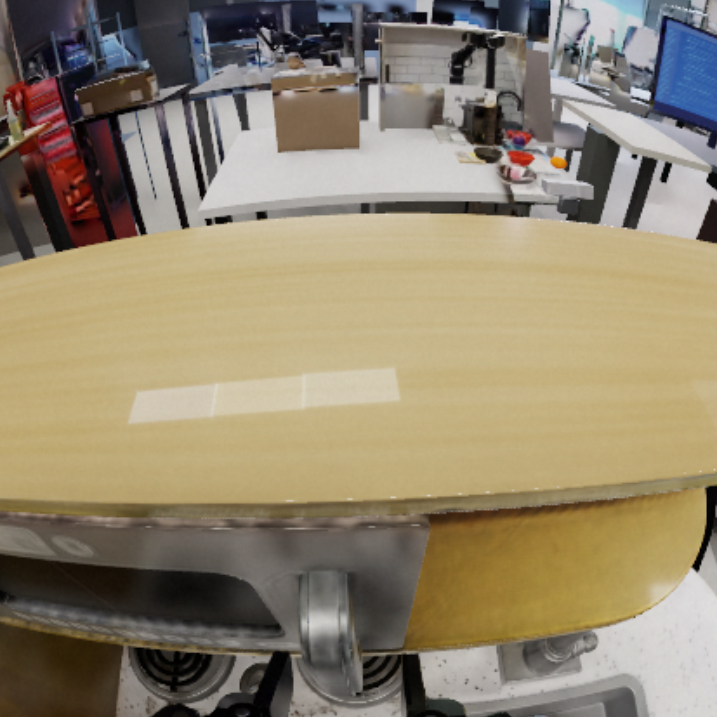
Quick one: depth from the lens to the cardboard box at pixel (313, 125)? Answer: Maybe 147.4 cm.
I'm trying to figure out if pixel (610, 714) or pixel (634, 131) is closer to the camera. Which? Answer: Pixel (610, 714) is in front.
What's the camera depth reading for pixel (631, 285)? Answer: I'd estimate 17.6 cm.
